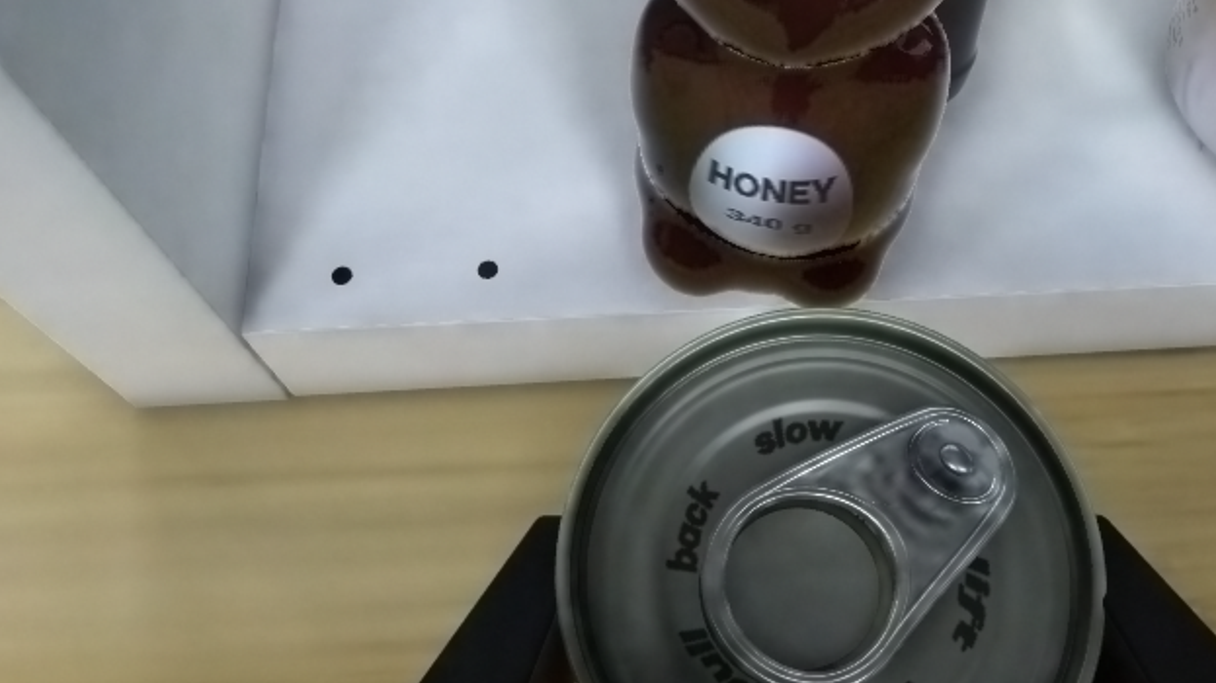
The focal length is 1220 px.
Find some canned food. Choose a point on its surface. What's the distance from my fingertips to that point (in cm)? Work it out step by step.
Where the fingertips would meet: pixel (802, 545), depth: about 13.6 cm
Canned food: pixel (721, 553), depth: about 12.2 cm
Ahead = object depth - fingertip depth = 12.2 - 13.6 = -1.4 cm
Right of the fingertips: about -0.9 cm
Down from the fingertips: about -0.2 cm
Total distance = sqrt(ahead^2 + right^2 + down^2) = sqrt((-1.4)^2 + (-0.9)^2 + (-0.2)^2) = 1.7 cm
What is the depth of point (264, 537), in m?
0.282
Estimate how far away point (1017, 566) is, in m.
0.123
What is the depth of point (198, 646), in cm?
27.1
